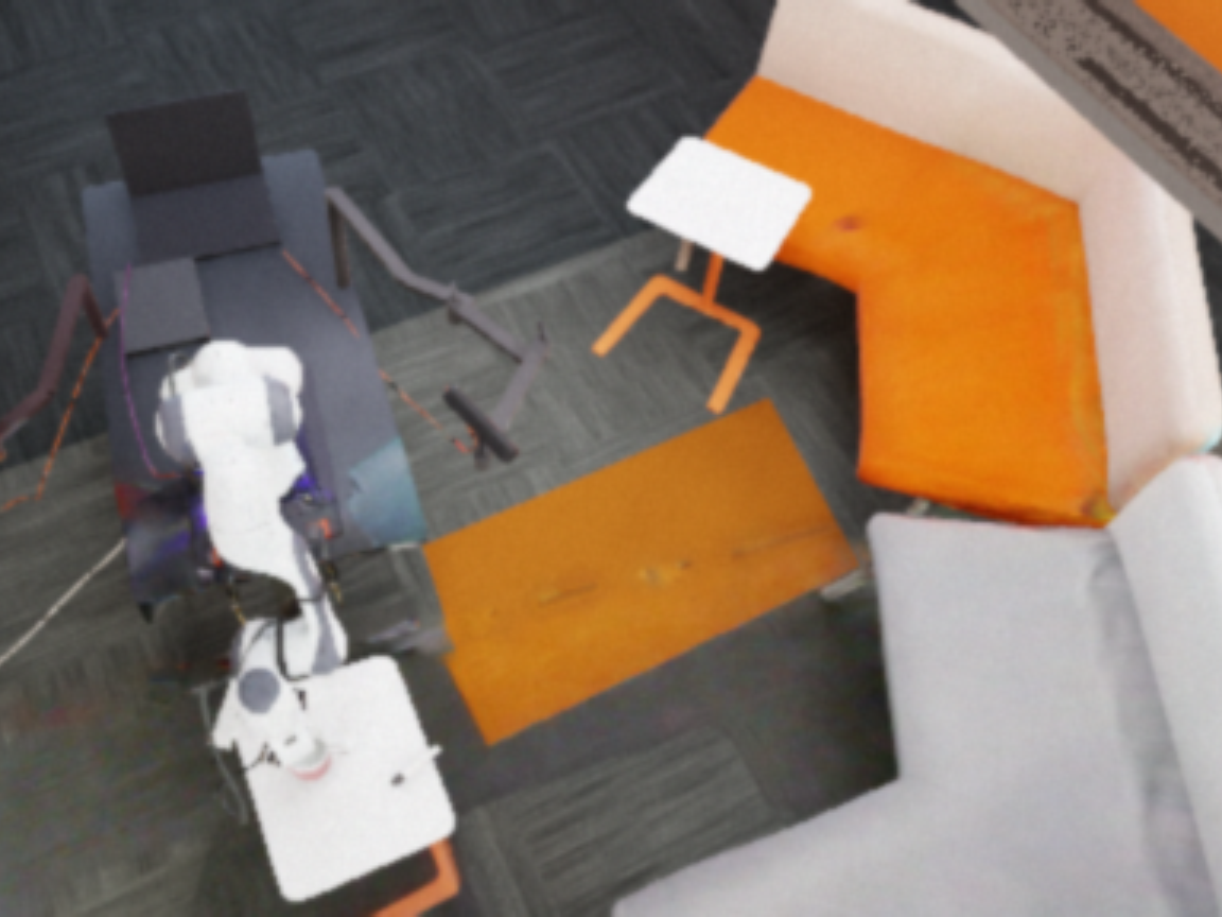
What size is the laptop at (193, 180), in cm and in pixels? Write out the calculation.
Physical size: about 38.6 cm
Opposite edges: (174, 99), (211, 257)
Apparent size = sqrt((211 - 174)^2 + (257 - 99)^2) = 162 px
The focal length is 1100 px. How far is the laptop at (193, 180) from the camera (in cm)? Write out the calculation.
Distance = focal length * physical size / apparent size = 1100 * 38.6 / 162 = 262.1 cm
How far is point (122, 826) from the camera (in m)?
2.778
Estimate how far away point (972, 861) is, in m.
2.317
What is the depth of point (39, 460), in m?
3.333
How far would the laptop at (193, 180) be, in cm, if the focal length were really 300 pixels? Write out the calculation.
Distance = focal length * physical size / apparent size = 300 * 38.6 / 162 = 71.5 cm
